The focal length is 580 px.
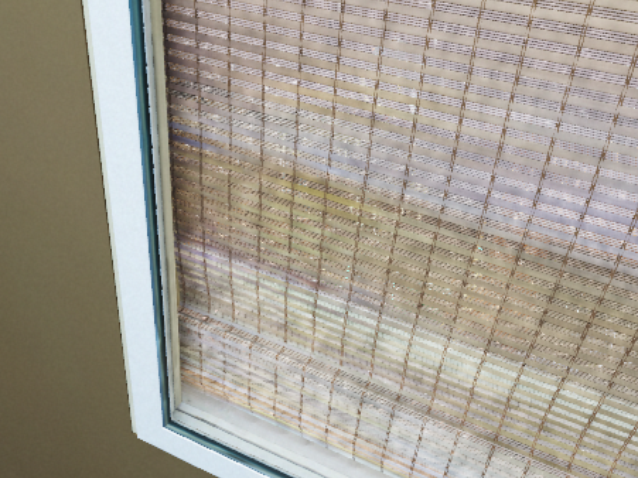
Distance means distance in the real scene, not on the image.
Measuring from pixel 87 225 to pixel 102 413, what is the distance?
406 mm

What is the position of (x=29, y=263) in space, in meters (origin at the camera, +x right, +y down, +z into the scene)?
(-0.475, 0.040, 0.972)

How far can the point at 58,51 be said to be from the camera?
73.6cm

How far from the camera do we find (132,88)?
2.311ft

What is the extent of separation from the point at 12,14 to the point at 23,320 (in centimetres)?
54.9

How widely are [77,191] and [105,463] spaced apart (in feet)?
1.98

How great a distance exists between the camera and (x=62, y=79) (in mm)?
754

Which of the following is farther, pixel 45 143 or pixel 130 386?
pixel 130 386

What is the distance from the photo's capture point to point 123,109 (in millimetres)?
726

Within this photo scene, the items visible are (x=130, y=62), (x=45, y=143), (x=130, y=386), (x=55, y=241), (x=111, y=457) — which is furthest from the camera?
(x=111, y=457)

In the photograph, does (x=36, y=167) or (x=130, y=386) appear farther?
(x=130, y=386)

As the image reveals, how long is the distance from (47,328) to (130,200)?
1.274 feet

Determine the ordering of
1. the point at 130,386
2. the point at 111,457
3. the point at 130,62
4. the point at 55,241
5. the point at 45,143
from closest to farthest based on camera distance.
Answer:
the point at 130,62
the point at 45,143
the point at 55,241
the point at 130,386
the point at 111,457

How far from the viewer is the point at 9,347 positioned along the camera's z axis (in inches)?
44.22

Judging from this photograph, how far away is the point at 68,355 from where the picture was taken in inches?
41.10

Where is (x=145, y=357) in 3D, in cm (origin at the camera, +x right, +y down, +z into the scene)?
(-27.7, 18.7, 93.9)

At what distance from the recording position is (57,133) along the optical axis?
803mm

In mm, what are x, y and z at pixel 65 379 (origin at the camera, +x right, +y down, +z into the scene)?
(-462, 256, 1085)

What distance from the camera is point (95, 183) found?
2.669 feet

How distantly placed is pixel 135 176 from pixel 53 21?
0.683 feet

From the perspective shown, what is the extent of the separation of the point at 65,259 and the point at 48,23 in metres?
0.36

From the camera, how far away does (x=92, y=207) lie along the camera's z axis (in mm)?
839

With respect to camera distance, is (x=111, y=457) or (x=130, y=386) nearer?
(x=130, y=386)
